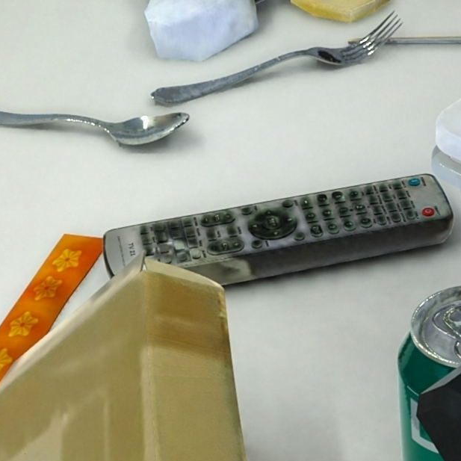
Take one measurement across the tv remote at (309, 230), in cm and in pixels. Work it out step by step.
Actual size: about 20.5 cm
Edge pixels: (105, 267), (451, 206)
Size in pixels = sqrt((451 - 105)^2 + (267 - 206)^2) = 351 px
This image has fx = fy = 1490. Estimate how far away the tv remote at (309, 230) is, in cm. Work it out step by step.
Distance = focal length * actual size / size in pixels = 1490 * 20.5 / 351 = 87.0 cm
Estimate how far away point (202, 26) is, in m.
1.06
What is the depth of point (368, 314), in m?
0.84
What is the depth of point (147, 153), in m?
0.98
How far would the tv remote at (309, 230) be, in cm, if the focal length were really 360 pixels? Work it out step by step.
Distance = focal length * actual size / size in pixels = 360 * 20.5 / 351 = 21.0 cm
